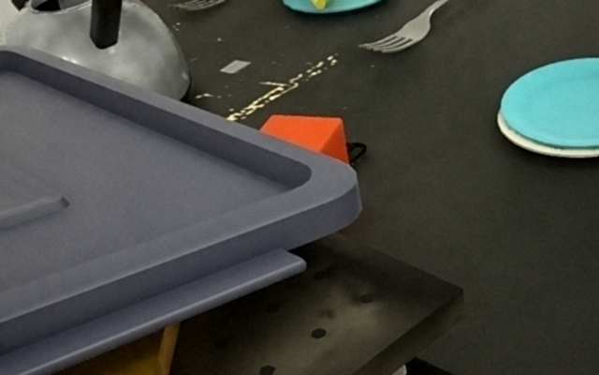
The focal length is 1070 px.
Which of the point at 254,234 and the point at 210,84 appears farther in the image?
the point at 210,84

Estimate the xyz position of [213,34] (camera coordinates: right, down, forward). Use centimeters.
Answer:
(-6.9, -12.3, 86.5)

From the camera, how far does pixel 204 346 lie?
0.390m

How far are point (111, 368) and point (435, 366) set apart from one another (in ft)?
0.573

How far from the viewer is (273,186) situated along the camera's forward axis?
1.408 feet

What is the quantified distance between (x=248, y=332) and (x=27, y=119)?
20.7 cm

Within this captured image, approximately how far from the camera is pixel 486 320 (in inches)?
19.94

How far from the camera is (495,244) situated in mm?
557

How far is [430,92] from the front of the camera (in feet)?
2.351

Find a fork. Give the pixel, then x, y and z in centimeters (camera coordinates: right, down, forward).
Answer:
(421, 27), at (9.1, -11.9, 79.8)

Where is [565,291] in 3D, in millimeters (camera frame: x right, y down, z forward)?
(128, 50, 516)

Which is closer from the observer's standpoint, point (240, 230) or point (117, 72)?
point (240, 230)

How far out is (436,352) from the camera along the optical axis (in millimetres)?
492

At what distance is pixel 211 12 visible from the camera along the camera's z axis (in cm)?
90.7

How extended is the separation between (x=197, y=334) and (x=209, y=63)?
0.447 m

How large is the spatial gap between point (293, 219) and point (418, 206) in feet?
0.772

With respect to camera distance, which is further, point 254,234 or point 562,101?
point 562,101

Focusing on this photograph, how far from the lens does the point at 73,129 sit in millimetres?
517
